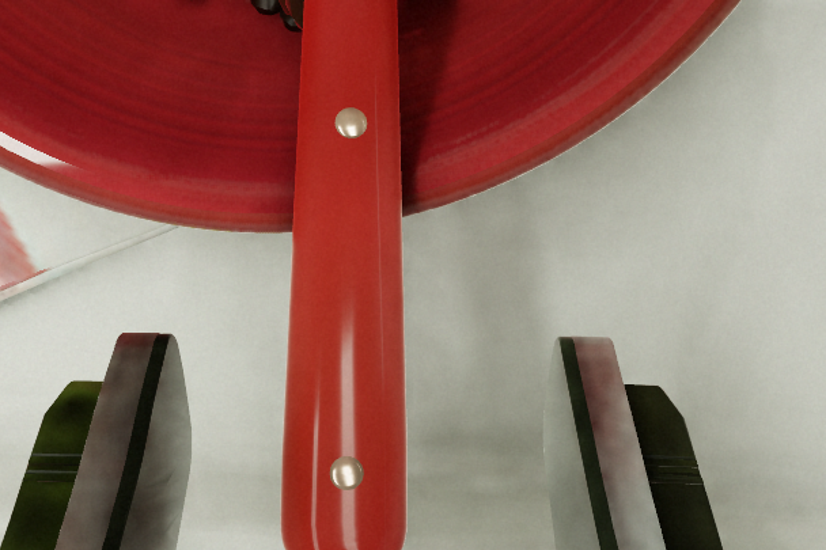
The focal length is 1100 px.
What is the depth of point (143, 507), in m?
0.116
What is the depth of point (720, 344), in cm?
24.0
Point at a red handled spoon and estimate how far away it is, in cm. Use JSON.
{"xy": [352, 169], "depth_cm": 15.6}
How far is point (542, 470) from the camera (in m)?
0.247
